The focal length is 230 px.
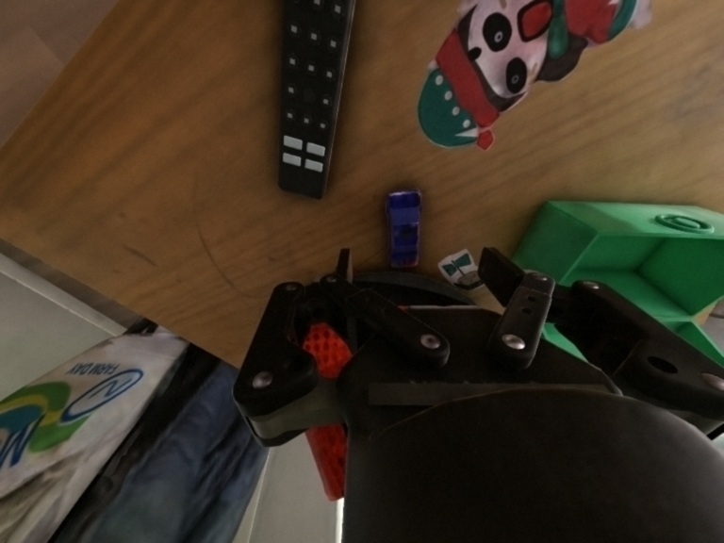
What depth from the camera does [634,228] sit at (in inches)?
5.73

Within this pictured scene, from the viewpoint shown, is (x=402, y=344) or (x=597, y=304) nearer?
(x=402, y=344)

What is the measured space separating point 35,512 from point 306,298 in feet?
1.41

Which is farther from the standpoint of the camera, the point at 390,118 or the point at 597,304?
the point at 390,118

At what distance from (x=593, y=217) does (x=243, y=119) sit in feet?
0.79

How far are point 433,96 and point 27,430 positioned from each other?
54.8cm

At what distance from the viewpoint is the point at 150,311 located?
0.865ft

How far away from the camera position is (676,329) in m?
0.20

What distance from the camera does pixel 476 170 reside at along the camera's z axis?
6.67 inches

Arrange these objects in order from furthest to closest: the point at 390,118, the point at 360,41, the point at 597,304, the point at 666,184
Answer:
the point at 666,184 > the point at 390,118 > the point at 360,41 > the point at 597,304

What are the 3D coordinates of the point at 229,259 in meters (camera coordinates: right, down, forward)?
(-0.125, -0.011, 0.218)

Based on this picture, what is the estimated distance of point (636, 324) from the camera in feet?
0.27

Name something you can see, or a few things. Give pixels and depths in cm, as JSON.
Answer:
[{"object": "black remote", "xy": [309, 143], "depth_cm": 14.2}, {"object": "small blue toy car", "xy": [409, 207], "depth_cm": 17.4}]

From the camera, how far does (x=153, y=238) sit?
20.2cm

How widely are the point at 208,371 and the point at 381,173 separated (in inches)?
18.60

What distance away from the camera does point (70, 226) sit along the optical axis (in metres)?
0.19

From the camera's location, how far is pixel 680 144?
161 millimetres

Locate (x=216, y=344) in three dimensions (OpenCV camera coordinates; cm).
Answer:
(-19.4, 9.8, 30.9)
